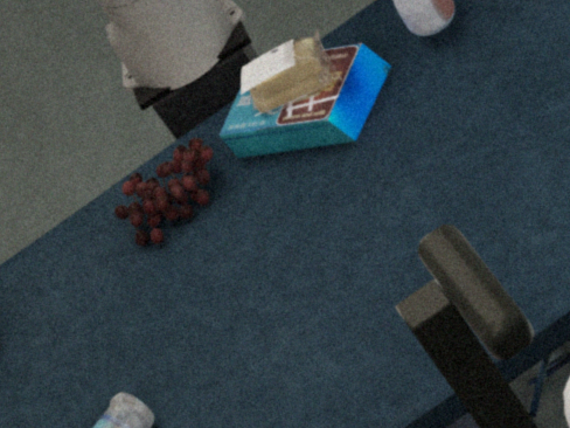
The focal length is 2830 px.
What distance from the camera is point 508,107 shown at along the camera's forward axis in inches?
131.73

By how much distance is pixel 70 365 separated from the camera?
3.422m

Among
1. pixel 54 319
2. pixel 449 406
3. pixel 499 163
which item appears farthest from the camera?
pixel 54 319

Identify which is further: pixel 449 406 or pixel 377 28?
pixel 377 28

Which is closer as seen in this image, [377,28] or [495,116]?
[495,116]

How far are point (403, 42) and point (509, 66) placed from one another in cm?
18.9

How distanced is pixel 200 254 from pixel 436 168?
0.319 metres

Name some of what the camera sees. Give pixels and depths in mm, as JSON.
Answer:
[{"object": "packaged food", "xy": [272, 74], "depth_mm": 3463}, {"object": "dark red grapes", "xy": [182, 158], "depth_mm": 3502}, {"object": "clear water bottle", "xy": [132, 415], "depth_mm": 3228}]

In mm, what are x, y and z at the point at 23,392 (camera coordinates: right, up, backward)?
(-316, -216, -3431)

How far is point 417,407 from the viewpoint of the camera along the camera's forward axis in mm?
3063

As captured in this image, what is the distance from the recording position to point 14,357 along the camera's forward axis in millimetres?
3490

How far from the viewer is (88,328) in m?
3.456

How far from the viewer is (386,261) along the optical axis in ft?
10.699

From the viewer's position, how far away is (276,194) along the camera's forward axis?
3.453 meters

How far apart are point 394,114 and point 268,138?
0.527ft

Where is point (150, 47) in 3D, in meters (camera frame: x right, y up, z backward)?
(-0.176, 0.217, -3.690)

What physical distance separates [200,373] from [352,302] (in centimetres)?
20.0

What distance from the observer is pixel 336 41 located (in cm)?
361.4
